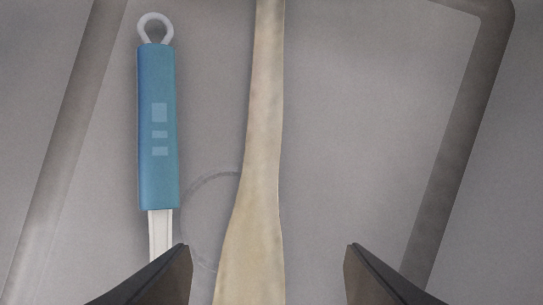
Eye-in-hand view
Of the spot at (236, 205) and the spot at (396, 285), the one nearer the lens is the spot at (396, 285).
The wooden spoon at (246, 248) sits 16.4 cm from the camera.
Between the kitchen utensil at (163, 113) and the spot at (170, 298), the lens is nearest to the spot at (170, 298).
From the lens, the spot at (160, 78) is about 15.5 cm away.
